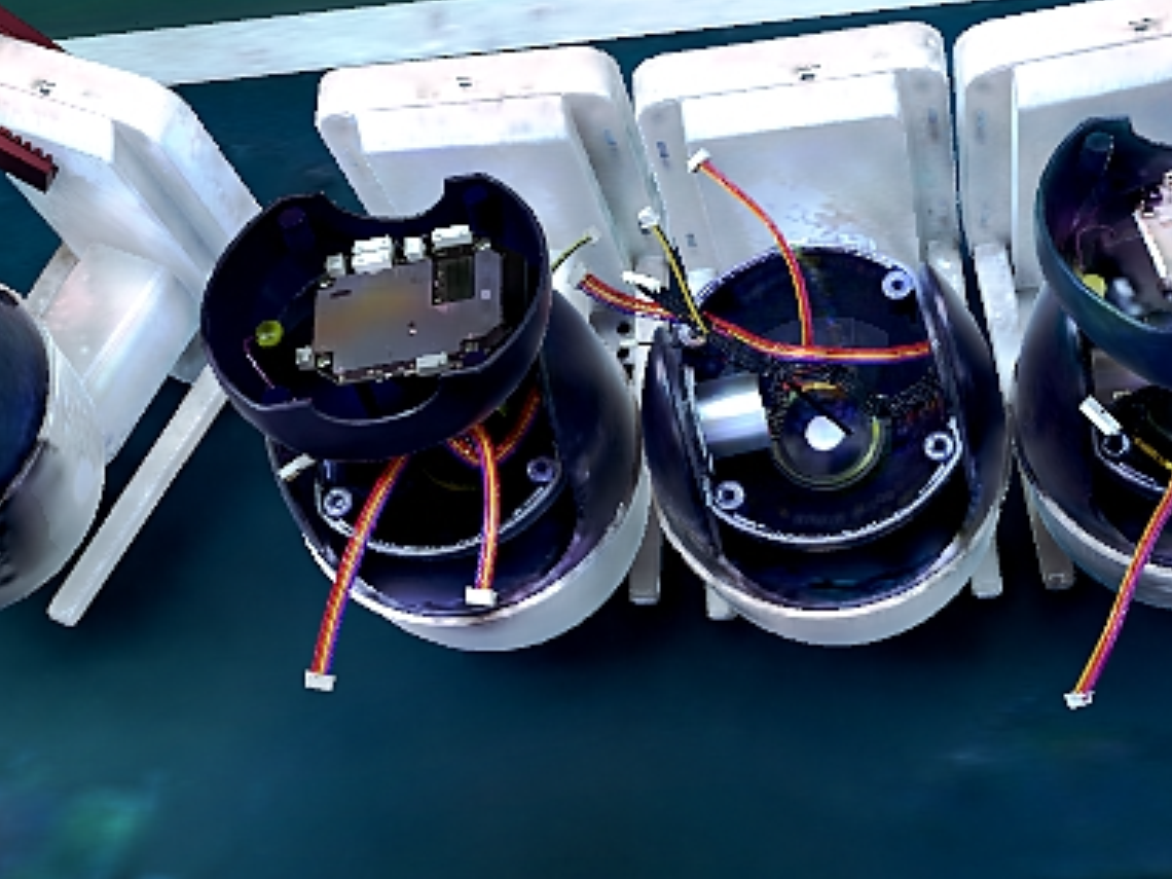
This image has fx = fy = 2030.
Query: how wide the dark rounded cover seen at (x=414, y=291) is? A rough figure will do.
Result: About 11 cm
